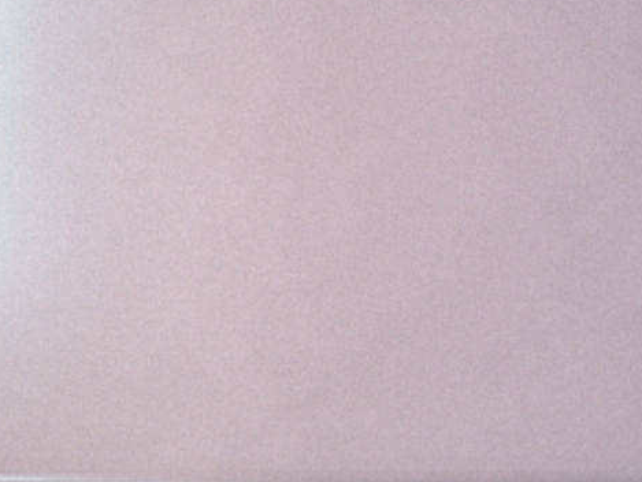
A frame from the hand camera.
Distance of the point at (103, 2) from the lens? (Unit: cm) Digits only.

20.2

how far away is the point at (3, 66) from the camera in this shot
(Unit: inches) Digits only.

7.9

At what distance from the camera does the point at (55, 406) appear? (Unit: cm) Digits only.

20.0

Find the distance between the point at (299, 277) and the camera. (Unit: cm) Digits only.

20.2

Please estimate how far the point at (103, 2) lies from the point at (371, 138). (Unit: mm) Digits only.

41

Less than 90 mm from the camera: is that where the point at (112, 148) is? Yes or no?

no

